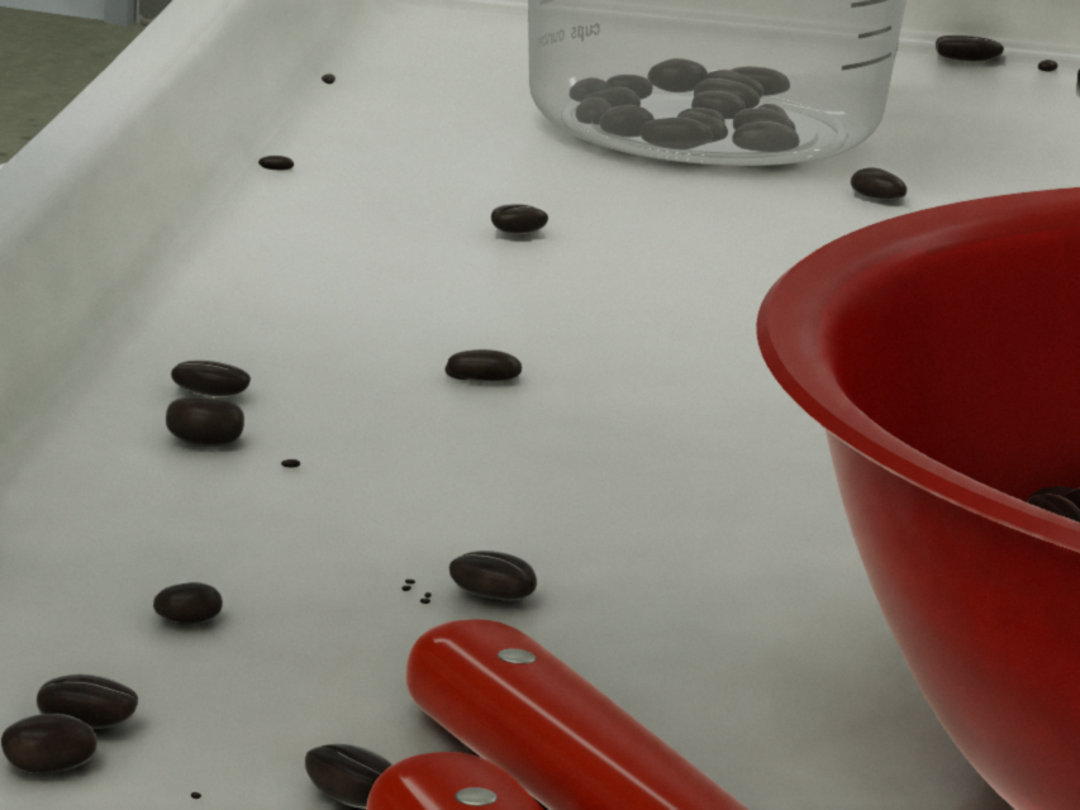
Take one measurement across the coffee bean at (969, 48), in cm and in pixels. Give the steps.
True span ≈ 1.4 cm
Opposite edges: (935, 48), (1004, 48)
Span in the image = 1004 - 935 = 69 px
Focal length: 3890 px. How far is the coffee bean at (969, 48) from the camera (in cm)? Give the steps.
Distance from the camera = focal length × true span / span in the image = 3890 × 1.4 / 69 = 78.9 cm
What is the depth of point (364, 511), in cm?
53.5
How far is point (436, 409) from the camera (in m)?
0.579
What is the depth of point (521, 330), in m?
0.619
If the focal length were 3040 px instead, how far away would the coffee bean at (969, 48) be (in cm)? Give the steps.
Distance from the camera = focal length × true span / span in the image = 3040 × 1.4 / 69 = 61.7 cm
